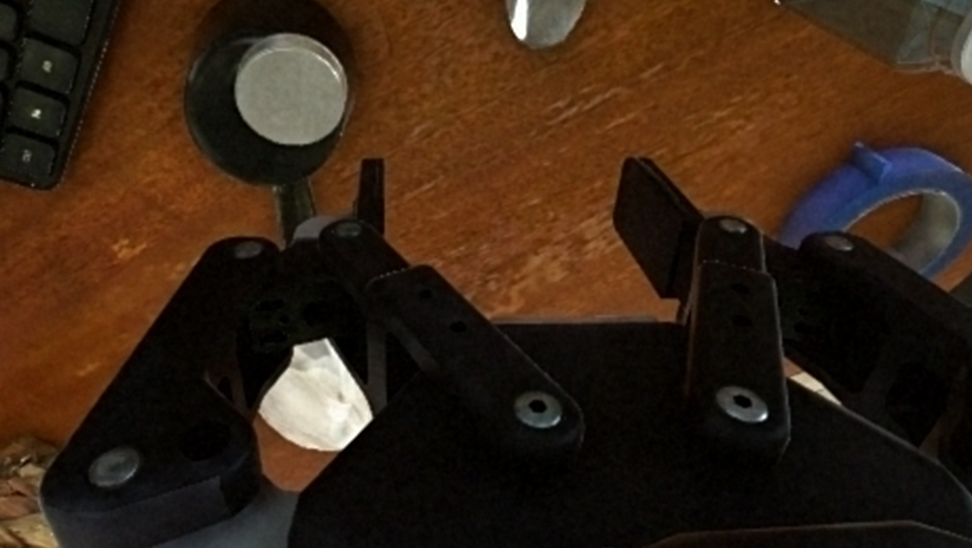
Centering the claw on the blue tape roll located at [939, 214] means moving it 30 cm to the right and 10 cm down.
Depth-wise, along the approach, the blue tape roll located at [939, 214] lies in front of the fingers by 15 cm.
